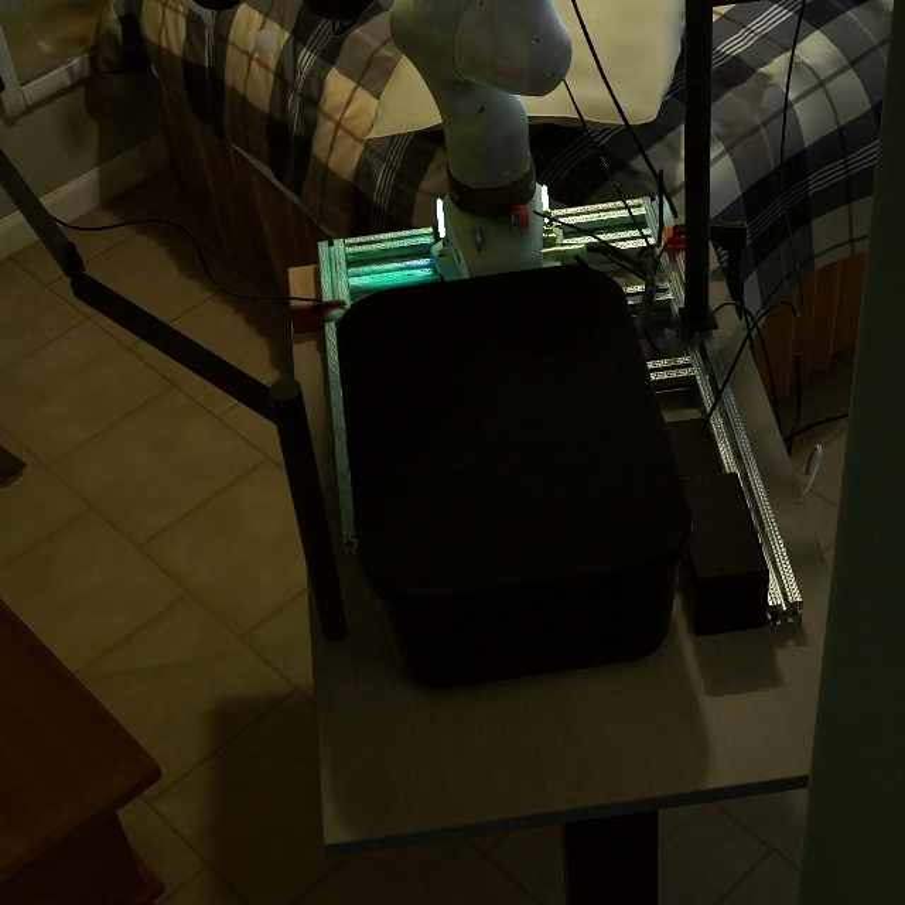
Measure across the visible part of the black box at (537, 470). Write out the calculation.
True size ≈ 35.5 cm
Endpoints: (353, 498), (672, 451)
Size in pixels = √((672 - 353)² + (498 - 451)²) = 322 px
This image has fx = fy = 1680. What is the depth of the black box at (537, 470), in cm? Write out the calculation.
Depth = focal length × true size / size in pixels = 1680 × 35.5 / 322 = 185.2 cm
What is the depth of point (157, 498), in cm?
316.9
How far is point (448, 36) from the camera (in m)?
2.10
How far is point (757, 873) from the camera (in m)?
2.51
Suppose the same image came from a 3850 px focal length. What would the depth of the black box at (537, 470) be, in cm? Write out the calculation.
Depth = focal length × true size / size in pixels = 3850 × 35.5 / 322 = 424.5 cm
